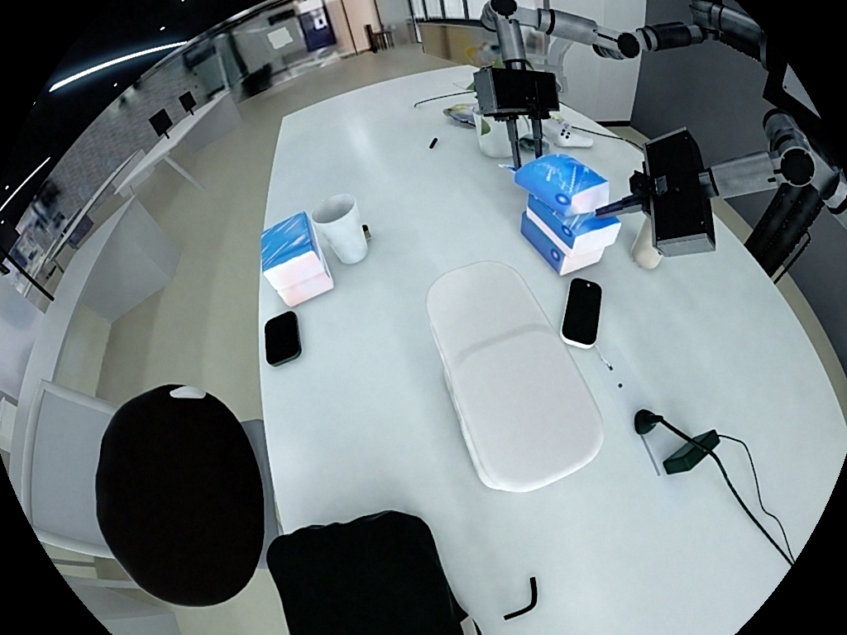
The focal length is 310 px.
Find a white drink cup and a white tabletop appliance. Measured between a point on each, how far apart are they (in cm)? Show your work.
White drink cup: pixel (346, 238), depth ≈ 53.2 cm
White tabletop appliance: pixel (523, 423), depth ≈ 19.9 cm
Gap in the image plane ≈ 30.3 cm
Depth gap = 53.2 - 19.9 = 33.3 cm
Distance = sqrt(gap in the image plane^2 + depth gap^2) = sqrt(30.3^2 + 33.3^2) = 45.0 cm
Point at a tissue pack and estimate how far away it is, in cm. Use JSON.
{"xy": [554, 174], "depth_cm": 40.5}
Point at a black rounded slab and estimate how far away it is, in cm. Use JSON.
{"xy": [584, 306], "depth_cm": 45.1}
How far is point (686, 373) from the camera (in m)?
0.368
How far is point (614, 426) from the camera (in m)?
0.359
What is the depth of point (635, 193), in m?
0.300
